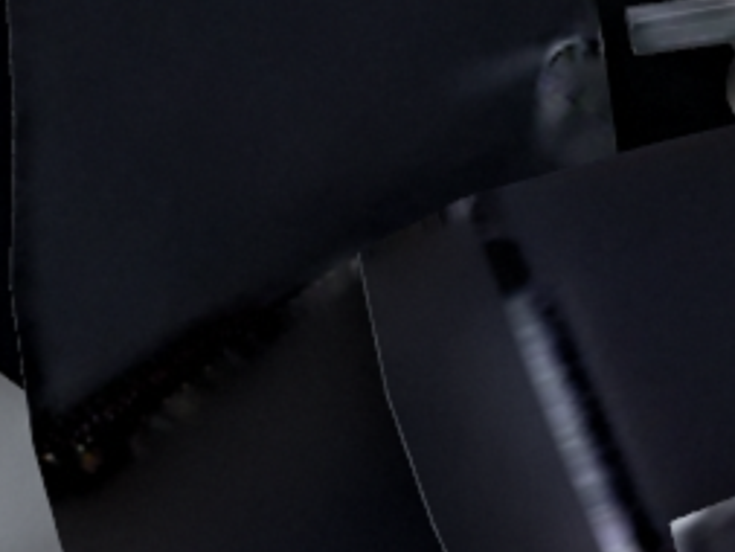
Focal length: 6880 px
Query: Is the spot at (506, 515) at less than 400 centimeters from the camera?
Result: yep
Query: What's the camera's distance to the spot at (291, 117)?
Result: 175 centimeters
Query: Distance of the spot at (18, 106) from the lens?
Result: 170 centimeters
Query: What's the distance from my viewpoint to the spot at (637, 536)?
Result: 168 centimeters
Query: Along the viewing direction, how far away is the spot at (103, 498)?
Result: 173 centimeters
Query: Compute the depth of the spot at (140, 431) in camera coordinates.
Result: 174 centimeters
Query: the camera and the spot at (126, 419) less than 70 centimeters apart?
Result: nope
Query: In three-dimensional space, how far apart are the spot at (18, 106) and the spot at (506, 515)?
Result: 16 centimeters
